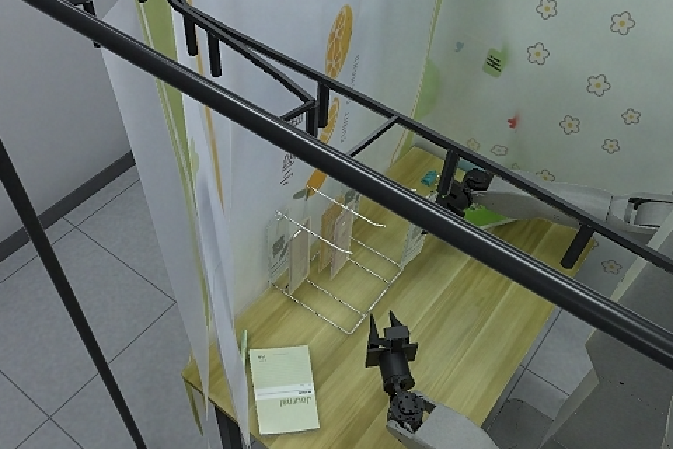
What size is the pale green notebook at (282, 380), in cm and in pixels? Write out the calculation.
Real size ~ 20.6 cm
Edges: (278, 348), (290, 434)
Size in pixels = sqrt((290 - 278)**2 + (434 - 348)**2) = 87 px
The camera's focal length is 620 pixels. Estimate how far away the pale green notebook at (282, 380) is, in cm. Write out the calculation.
Depth = focal length * real size / size in pixels = 620 * 20.6 / 87 = 146.8 cm
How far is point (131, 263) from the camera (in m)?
2.546
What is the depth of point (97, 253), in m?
2.573
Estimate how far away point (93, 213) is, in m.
2.704
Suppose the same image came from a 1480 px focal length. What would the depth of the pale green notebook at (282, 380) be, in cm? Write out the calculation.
Depth = focal length * real size / size in pixels = 1480 * 20.6 / 87 = 350.4 cm
